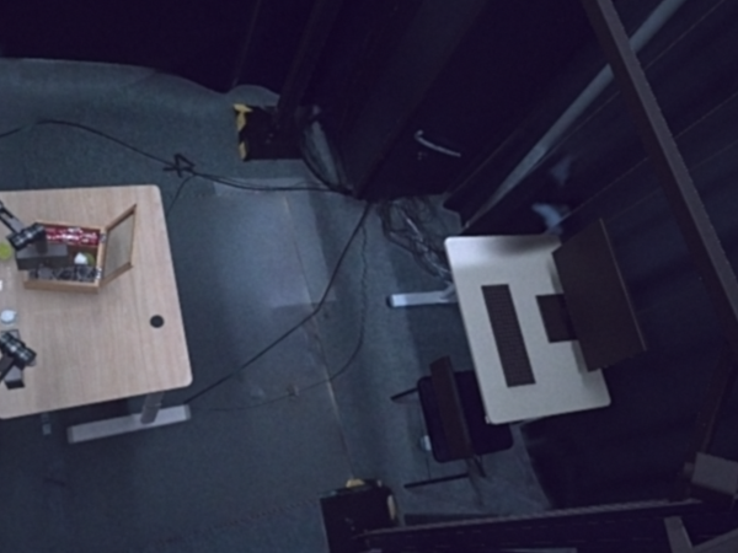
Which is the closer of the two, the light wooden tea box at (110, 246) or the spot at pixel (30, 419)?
the light wooden tea box at (110, 246)
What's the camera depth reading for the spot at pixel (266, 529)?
~2.71 m
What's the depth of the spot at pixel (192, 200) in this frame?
~3.19 m
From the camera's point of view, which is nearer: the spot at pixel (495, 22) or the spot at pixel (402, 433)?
the spot at pixel (495, 22)
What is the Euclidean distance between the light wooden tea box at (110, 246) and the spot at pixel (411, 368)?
~1.68 m
